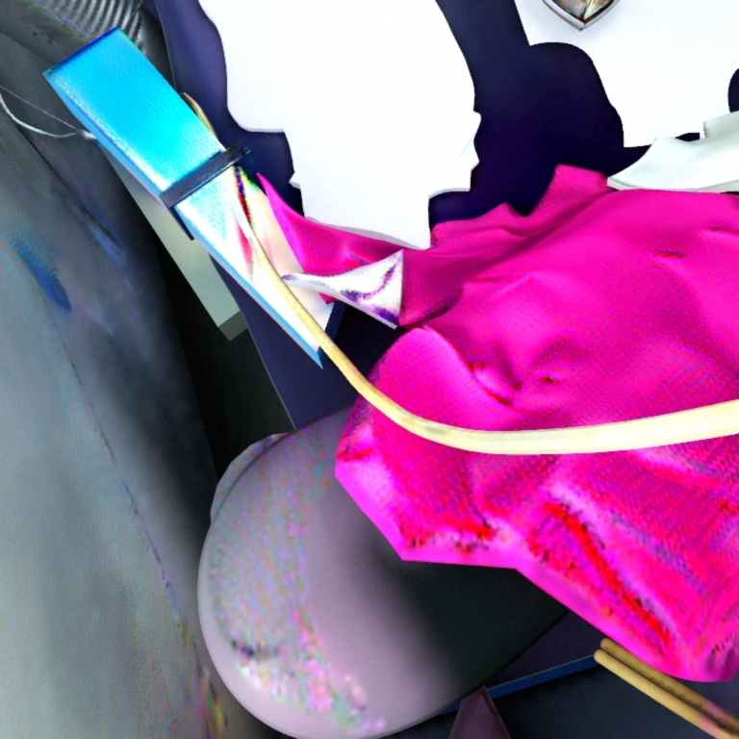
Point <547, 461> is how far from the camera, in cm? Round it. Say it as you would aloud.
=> Thirty-one centimetres
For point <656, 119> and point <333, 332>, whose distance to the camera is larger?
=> Point <656, 119>
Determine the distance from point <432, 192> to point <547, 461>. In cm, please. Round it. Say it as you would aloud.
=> Thirty-eight centimetres
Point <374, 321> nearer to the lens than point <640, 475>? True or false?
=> False
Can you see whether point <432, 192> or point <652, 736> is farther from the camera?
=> Point <432, 192>
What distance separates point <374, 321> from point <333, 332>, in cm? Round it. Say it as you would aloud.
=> Six centimetres
